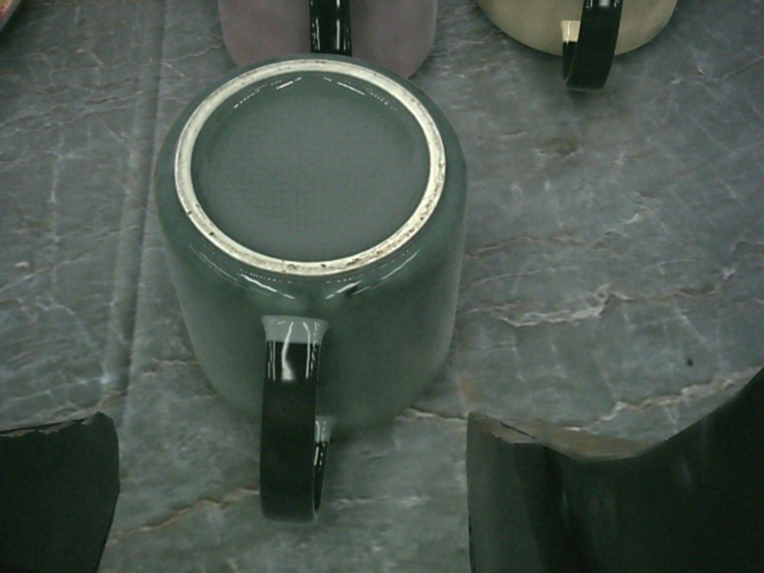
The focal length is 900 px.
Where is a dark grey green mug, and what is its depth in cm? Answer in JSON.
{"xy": [304, 185], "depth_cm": 23.6}
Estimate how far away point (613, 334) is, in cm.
31.2
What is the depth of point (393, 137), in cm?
24.4
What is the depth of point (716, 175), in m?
0.346
